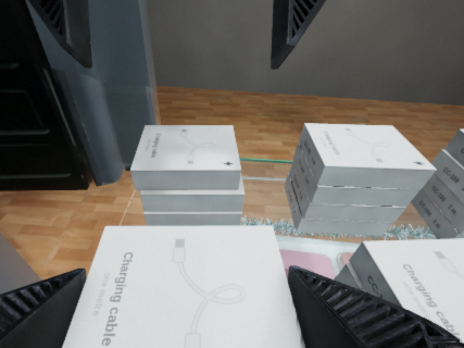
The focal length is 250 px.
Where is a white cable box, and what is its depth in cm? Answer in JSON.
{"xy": [182, 198], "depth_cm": 19.4}
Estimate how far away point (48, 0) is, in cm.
11.0
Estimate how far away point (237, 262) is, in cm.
10.5
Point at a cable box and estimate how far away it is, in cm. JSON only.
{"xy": [339, 209], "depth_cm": 21.6}
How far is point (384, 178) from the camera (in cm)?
19.0
